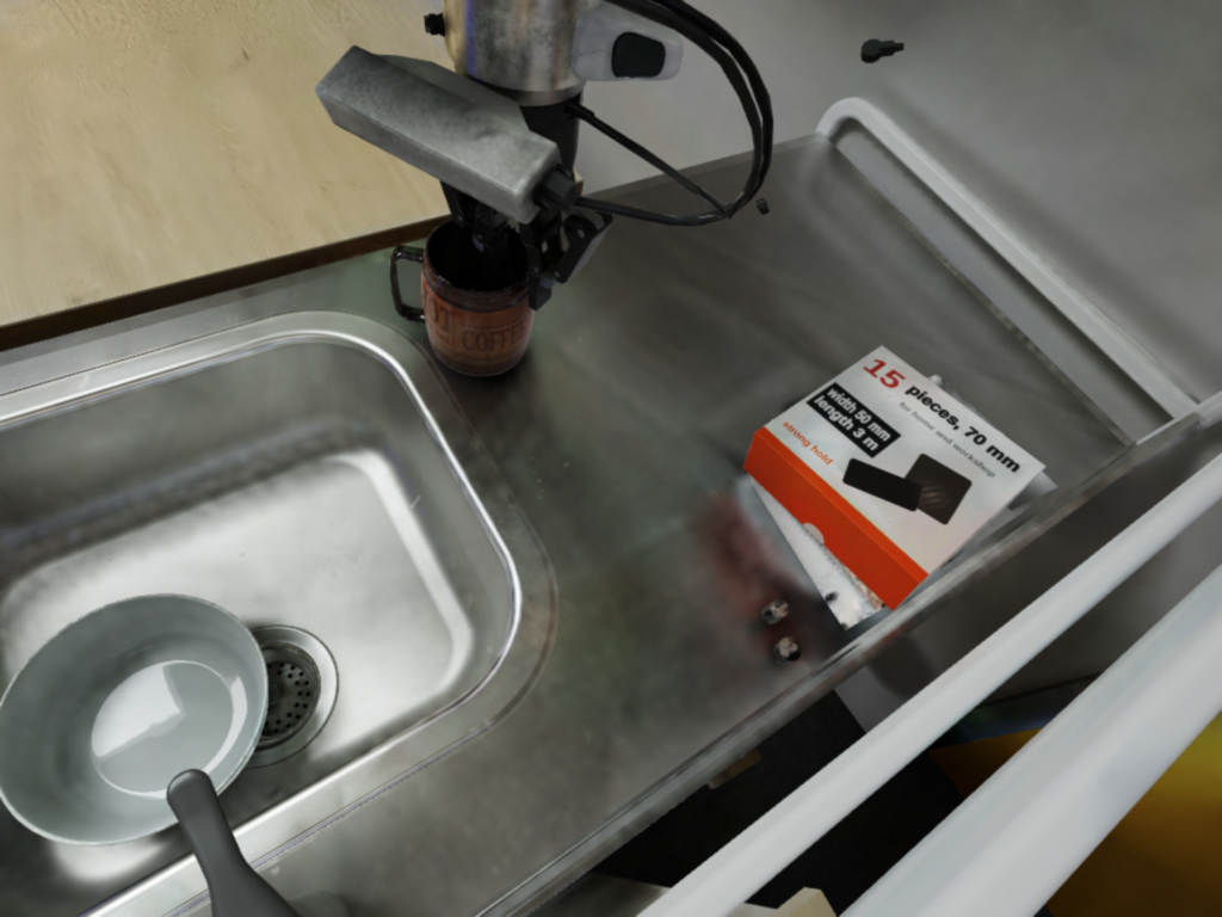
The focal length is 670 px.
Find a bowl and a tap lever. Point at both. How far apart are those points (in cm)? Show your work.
Bowl: pixel (167, 699), depth ≈ 55.7 cm
Tap lever: pixel (227, 892), depth ≈ 30.6 cm
Gap across the image ≈ 19.3 cm
Depth gap = 55.7 - 30.6 = 25.1 cm
Straight-line distance = √(gap across the image² + depth gap²) = √(19.3² + 25.1²) = 31.7 cm
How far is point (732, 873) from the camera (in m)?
0.178
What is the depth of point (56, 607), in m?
0.579
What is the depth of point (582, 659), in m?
0.493
